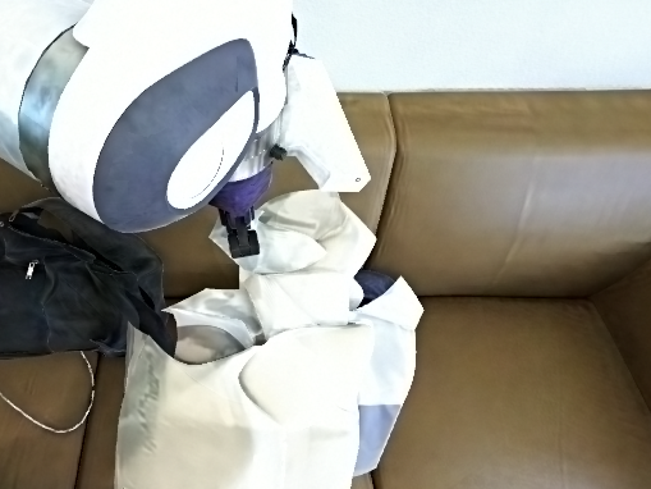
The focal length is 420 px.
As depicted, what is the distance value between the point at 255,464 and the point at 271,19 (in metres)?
0.345

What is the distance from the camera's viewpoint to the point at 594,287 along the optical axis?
3.720ft

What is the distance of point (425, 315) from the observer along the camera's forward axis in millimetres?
1059

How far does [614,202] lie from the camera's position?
0.889 m

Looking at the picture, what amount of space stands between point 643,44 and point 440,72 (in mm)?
309

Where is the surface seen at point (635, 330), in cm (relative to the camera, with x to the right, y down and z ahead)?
(61.9, 18.3, 108.4)

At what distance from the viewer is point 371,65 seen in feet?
2.443

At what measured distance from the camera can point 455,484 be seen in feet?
2.864

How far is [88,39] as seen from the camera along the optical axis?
0.151 m

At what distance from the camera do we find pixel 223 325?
16.71 inches

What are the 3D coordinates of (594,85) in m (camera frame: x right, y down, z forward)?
(0.445, -0.287, 0.876)

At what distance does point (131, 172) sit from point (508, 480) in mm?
966

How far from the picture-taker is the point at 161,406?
1.234 feet

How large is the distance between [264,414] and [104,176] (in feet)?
1.005

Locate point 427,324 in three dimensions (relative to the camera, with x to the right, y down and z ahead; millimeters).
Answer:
(200, 183, 1044)

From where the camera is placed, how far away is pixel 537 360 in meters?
1.052
